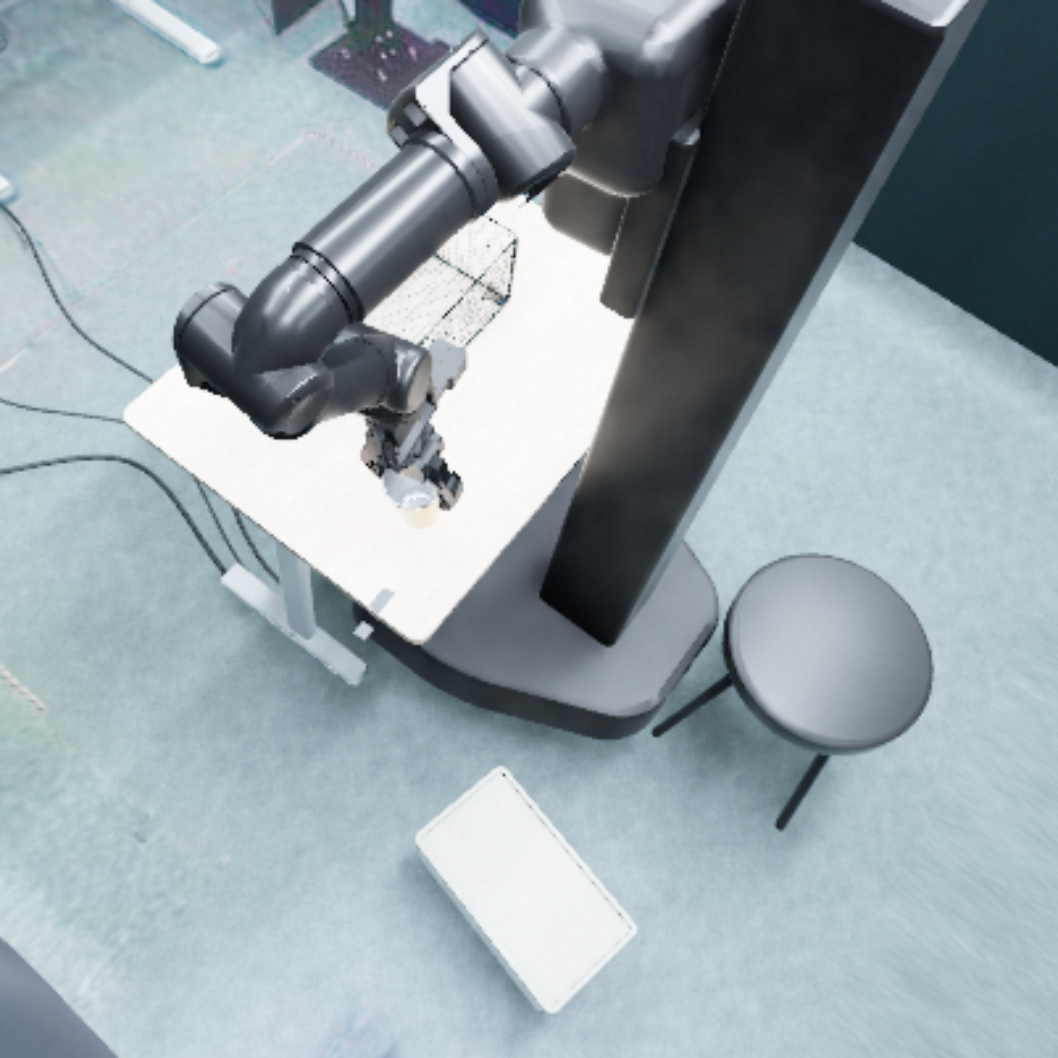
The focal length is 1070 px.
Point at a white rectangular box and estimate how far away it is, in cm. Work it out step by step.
Location: (540, 904)
Edge pixels: (451, 805), (593, 976)
Size in the image = √((593 − 451)² + (976 − 805)²) = 222 px
Real size ≈ 35.0 cm
Distance = focal length × real size ÷ size in the image = 1070 × 35.0 ÷ 222 = 168.7 cm
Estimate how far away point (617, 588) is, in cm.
174.1
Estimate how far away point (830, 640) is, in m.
1.776
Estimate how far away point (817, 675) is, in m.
1.743
